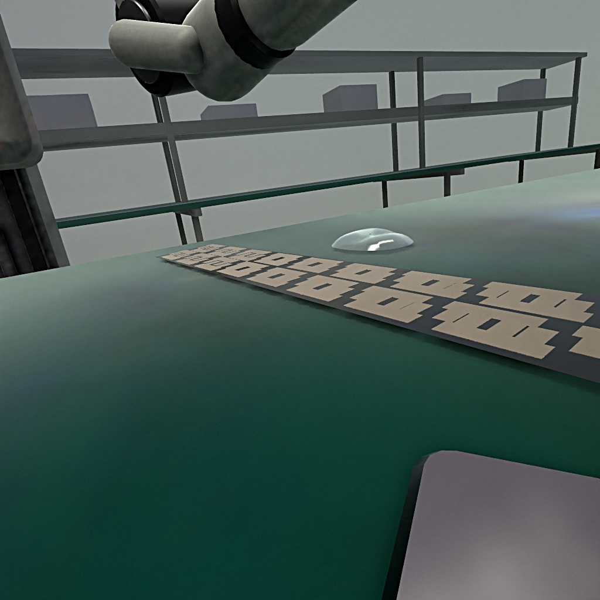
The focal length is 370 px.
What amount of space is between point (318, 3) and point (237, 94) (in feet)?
0.379

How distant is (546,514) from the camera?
0.039m

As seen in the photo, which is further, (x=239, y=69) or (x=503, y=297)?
(x=239, y=69)

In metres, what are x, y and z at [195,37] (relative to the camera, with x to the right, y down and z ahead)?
(-0.079, -0.199, 0.278)

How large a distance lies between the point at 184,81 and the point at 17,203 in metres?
0.274

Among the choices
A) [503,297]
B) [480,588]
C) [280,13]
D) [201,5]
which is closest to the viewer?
[480,588]

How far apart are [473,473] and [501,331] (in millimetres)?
66

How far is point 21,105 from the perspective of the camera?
361mm

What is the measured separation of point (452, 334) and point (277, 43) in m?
0.253

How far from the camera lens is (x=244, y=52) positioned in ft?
0.884

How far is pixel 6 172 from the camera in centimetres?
43.8

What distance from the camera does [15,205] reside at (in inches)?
17.66

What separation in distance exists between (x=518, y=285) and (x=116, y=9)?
16.10 inches

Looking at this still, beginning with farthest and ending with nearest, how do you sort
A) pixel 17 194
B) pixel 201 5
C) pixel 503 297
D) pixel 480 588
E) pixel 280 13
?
pixel 17 194
pixel 201 5
pixel 280 13
pixel 503 297
pixel 480 588

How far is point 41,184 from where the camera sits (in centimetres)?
53.0

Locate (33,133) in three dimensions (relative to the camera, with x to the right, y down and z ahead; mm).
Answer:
(-274, -170, 377)

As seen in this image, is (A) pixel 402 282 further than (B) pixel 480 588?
Yes

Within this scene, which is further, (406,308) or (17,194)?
(17,194)

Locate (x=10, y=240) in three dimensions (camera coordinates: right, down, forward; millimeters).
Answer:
(-367, -75, 467)

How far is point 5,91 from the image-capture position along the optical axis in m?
0.340

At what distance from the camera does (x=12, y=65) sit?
363 millimetres

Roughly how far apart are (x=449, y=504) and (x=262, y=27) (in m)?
0.294

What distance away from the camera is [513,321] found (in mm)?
105
